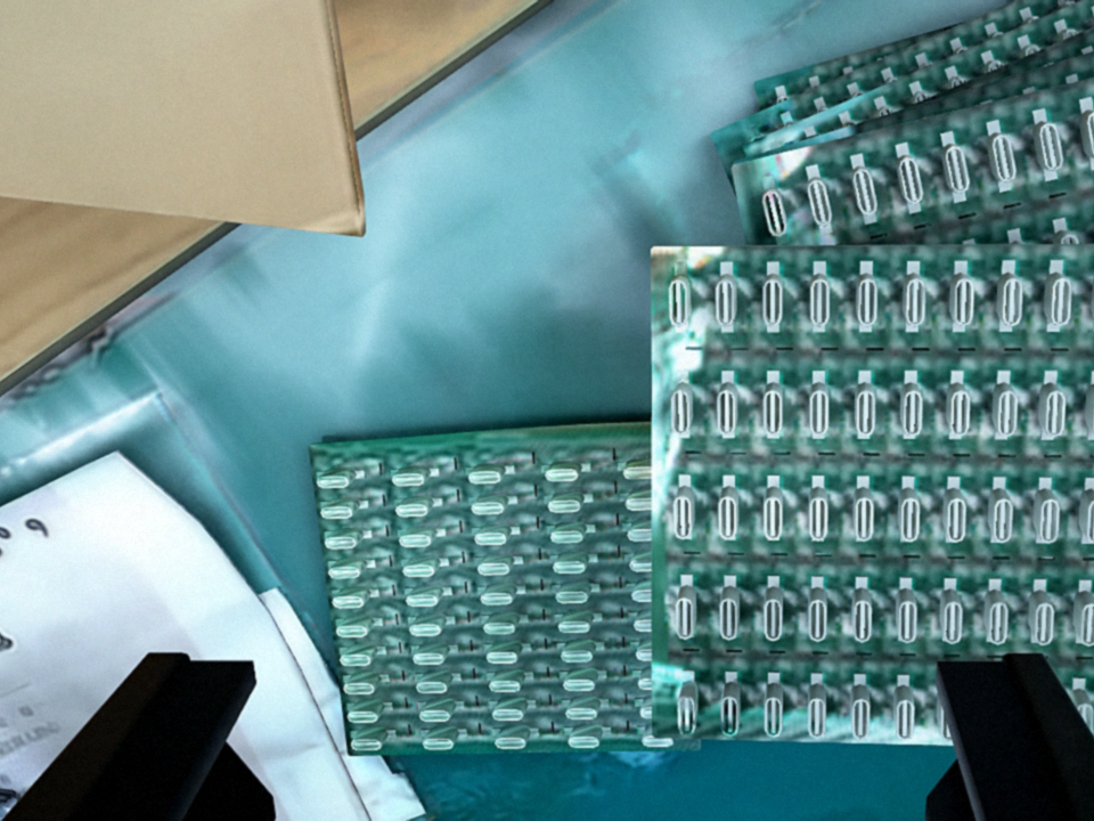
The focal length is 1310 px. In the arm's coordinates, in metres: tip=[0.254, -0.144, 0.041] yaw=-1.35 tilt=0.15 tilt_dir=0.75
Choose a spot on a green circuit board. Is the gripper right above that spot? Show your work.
Green circuit board: pixel (585, 667)
Going straight down, the gripper lands at: (658, 509)
Error right in the picture ≈ -0.027 m
Error up in the picture ≈ -0.069 m
Picture right, in the arm's axes = (cos(yaw), sin(yaw)) = (cos(-1.35), sin(-1.35)) = (0.219, -0.976)
Picture up, in the arm's axes = (-sin(yaw), cos(yaw)) = (0.976, 0.219)
Move = error right × picture right + error up × picture up = -0.027 × (0.219, -0.976) + (-0.069) × (0.976, 0.219) = (-0.073, 0.011) m
Target = tip + move = (0.254, -0.144) + (-0.073, 0.011) = (0.181, -0.133) m
Distance to move = √((-0.073)² + 0.011²) = 0.074 m
Lined up (within 0.02 m)? 0.074 ≥ 0.02, so no
